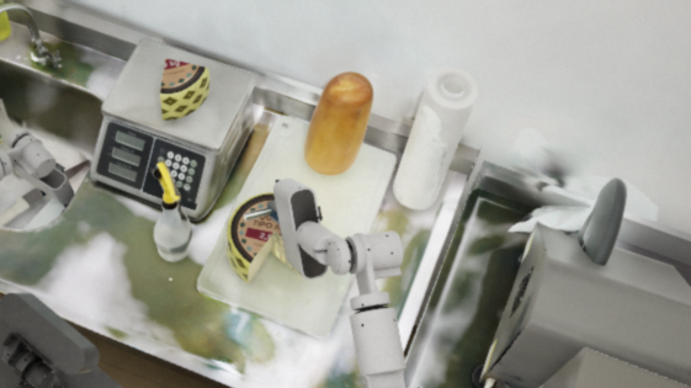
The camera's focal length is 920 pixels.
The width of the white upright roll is 0.3 ft.
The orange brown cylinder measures 0.4 ft across.
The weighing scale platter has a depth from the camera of 6.7 ft.
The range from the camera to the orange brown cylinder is 6.6 ft.
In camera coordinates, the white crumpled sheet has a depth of 6.6 ft.
